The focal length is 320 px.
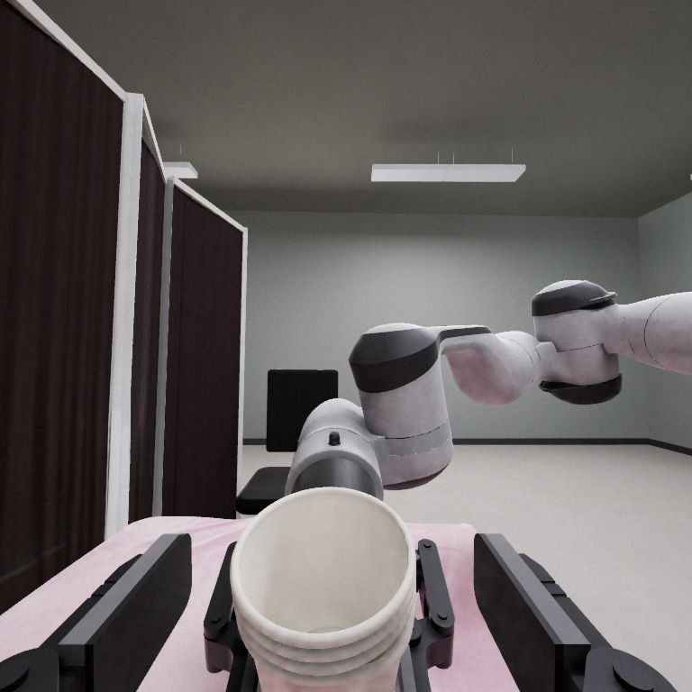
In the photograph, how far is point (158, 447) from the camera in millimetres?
1211

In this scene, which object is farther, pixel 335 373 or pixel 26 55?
pixel 335 373

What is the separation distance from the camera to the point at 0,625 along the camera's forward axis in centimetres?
39.3

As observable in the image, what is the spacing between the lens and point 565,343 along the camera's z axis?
526 mm

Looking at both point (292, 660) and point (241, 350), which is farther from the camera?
point (241, 350)

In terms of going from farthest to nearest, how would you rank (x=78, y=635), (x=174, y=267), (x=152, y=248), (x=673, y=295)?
(x=174, y=267), (x=152, y=248), (x=673, y=295), (x=78, y=635)

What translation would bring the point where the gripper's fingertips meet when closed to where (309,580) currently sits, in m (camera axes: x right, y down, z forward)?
(-0.015, 0.058, 0.065)

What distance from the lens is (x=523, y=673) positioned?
6.9 cm

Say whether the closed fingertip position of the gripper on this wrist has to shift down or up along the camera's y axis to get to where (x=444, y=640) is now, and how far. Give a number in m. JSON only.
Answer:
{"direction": "down", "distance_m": 0.079}

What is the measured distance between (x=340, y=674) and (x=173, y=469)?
140.0 centimetres

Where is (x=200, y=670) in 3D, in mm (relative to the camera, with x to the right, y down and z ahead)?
(-153, 342, 337)

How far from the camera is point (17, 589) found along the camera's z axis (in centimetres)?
62.9

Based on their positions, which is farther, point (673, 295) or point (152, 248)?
point (152, 248)

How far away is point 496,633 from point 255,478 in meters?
1.624

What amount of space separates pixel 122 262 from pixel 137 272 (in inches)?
5.96

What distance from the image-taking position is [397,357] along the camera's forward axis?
0.313 m

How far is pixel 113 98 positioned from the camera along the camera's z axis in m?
0.838

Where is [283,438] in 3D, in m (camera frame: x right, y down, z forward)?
(-0.346, 0.510, 1.765)

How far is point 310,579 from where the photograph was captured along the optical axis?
16.8 centimetres

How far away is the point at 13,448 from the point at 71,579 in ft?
1.061

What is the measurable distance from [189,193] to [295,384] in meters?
1.034

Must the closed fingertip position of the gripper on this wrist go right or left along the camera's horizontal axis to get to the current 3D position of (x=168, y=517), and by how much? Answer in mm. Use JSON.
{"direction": "left", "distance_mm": 369}

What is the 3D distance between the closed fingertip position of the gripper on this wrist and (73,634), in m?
0.064

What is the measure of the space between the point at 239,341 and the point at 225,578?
159.4 centimetres

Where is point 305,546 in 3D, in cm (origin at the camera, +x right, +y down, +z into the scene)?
(-2.1, 10.4, 16.5)

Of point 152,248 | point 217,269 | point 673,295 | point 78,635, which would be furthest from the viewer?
point 217,269

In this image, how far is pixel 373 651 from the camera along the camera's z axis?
102 mm
